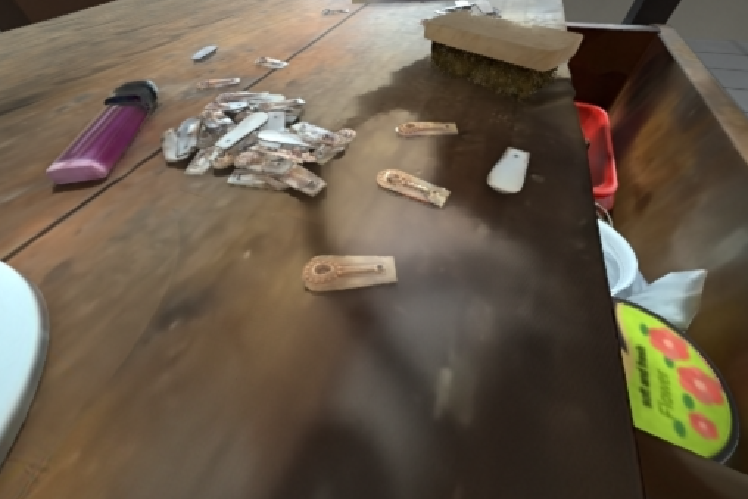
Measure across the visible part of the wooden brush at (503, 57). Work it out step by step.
Real size ≈ 6.9 cm
Endpoints: (431, 43), (556, 68)
Size in pixels = √((556 − 431)² + (68 − 43)²) = 127 px
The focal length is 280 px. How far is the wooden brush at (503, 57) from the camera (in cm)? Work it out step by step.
Depth = focal length × real size / size in pixels = 280 × 6.9 / 127 = 15.2 cm
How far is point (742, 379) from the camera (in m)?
0.148
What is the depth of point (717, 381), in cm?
14.6
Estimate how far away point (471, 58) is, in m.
0.152
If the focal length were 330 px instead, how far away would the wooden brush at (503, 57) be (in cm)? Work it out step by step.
Depth = focal length × real size / size in pixels = 330 × 6.9 / 127 = 17.9 cm
